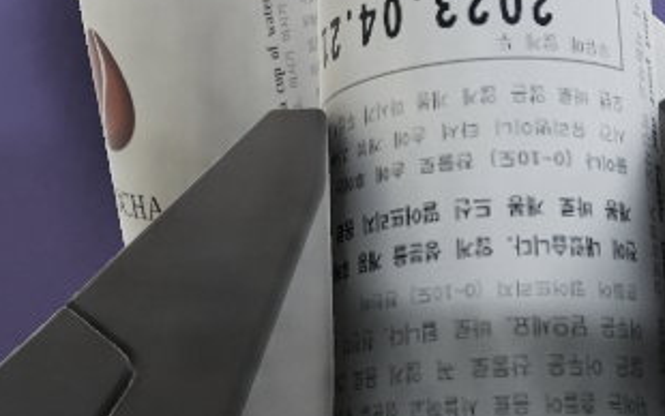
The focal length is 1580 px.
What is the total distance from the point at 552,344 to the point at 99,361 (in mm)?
34

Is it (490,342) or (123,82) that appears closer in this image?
(490,342)

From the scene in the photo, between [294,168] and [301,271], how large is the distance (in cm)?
1.2

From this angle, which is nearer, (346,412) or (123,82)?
(346,412)

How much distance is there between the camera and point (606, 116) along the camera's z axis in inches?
3.97

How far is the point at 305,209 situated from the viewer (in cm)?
8.9

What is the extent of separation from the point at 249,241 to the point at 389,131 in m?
0.02

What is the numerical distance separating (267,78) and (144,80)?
0.01 m

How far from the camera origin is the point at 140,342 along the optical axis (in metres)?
0.07

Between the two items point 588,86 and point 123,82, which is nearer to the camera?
point 588,86

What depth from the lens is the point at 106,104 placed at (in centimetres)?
15.2

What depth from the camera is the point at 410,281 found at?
0.323 feet

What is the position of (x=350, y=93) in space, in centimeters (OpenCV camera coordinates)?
(0.1, -0.8, 10.4)

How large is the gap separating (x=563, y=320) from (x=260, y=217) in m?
0.02

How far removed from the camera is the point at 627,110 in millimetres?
102

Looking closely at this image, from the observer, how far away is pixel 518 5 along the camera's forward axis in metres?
0.10

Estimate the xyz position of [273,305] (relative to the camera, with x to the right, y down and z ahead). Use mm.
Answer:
(-3, 5, 77)

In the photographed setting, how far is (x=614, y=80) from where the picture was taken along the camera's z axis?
102 millimetres

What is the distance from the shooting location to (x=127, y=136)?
0.493 ft

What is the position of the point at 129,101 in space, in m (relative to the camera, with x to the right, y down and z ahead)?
(-0.019, -0.010, 0.149)
